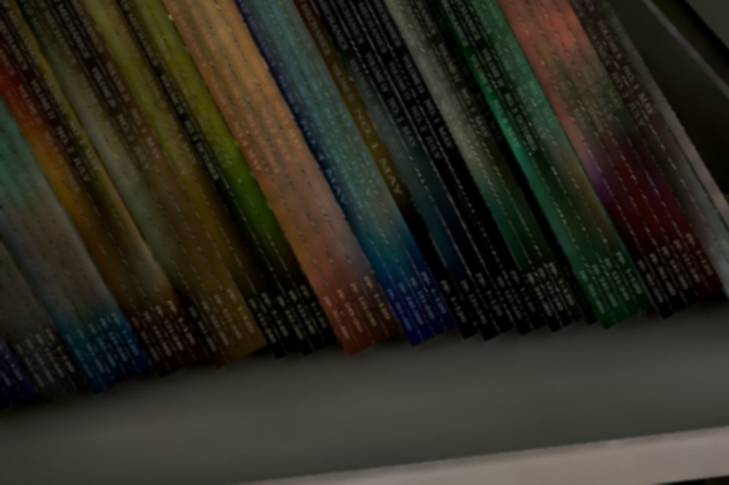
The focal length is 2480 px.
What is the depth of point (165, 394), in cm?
120.0
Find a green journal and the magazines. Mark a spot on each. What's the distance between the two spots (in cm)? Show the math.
Green journal: pixel (571, 222), depth ~ 122.3 cm
Magazines: pixel (83, 66), depth ~ 116.1 cm
Offset in the image plane ~ 24.2 cm
Depth offset = 122.3 - 116.1 = 6.2 cm
Distance = sqrt(offset in the image plane**2 + depth offset**2) = sqrt(24.2**2 + 6.2**2) = 25.0 cm
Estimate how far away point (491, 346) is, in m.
1.24
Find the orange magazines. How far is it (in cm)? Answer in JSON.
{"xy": [208, 39], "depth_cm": 116.4}
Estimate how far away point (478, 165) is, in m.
1.21
